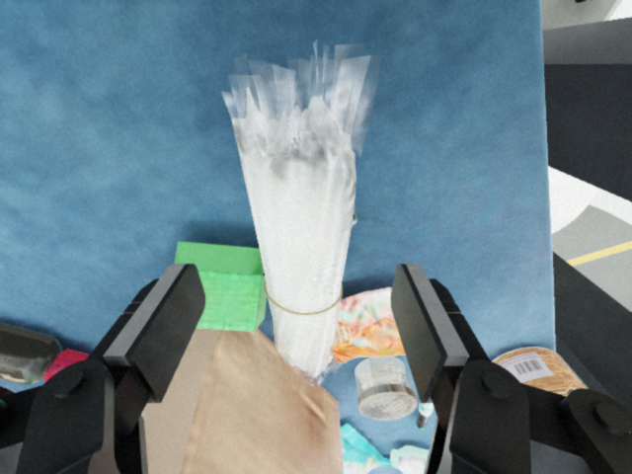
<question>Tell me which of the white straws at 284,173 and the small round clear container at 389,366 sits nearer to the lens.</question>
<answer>The white straws</answer>
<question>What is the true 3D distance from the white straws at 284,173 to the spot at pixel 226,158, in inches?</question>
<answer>Approximately 3.3 inches</answer>
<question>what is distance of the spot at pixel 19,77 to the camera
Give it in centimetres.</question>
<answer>Approximately 14.6 centimetres</answer>
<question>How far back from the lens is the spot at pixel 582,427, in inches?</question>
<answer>Approximately 1.9 inches</answer>
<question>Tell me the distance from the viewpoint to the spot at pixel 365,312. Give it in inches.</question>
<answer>Approximately 8.5 inches</answer>
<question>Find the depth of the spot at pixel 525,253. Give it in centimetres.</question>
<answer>Approximately 21.5 centimetres</answer>
